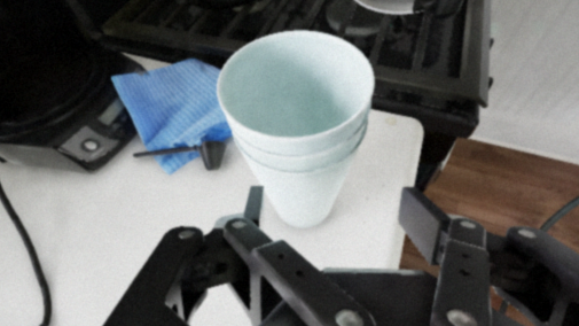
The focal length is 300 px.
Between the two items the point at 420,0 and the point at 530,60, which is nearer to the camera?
the point at 420,0

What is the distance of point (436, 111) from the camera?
36.0 cm

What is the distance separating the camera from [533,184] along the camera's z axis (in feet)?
4.334

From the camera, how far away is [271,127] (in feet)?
0.811

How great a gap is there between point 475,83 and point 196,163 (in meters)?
0.319

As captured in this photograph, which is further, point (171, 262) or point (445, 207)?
point (445, 207)

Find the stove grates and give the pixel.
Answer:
(478,4)

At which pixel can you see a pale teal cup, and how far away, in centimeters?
(320, 192), 20.8 centimeters

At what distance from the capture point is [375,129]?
350 millimetres

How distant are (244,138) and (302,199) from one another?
0.070 m

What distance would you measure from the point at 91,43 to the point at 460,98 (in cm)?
46.6

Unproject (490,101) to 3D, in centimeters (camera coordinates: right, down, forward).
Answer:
(82.9, -25.5, 126.6)

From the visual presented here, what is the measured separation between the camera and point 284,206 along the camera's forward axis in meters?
0.236

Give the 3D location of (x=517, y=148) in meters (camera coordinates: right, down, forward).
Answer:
(1.043, -0.067, 1.409)

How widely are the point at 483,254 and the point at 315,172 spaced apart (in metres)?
0.094

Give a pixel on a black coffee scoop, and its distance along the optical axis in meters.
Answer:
(208, 152), 0.316 meters

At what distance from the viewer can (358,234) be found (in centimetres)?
28.5

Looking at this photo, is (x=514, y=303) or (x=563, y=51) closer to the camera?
(x=514, y=303)

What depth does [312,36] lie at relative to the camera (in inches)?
7.65

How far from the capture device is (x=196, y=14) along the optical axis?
561 millimetres
